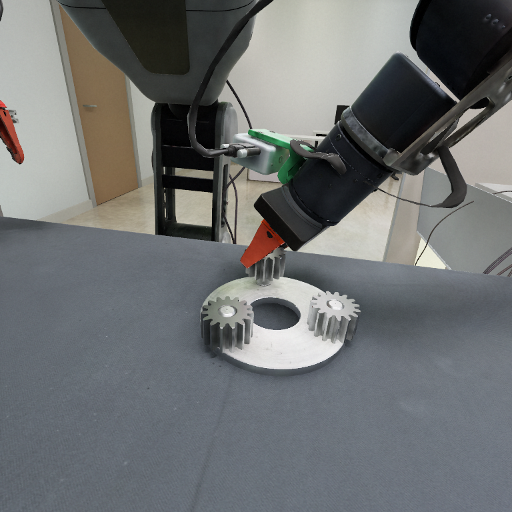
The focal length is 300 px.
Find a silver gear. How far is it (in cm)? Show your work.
Location: (333, 329)
Endpoints: (308, 311), (357, 323)
Size in pixels = sqrt((357 - 308)^2 + (323 - 311)^2) = 50 px
True size ≈ 4.2 cm
Depth = focal length * true size / size in pixels = 300 * 4.2 / 50 = 25.2 cm
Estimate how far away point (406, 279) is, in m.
0.37
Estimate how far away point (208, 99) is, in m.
0.58
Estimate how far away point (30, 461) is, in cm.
16.3
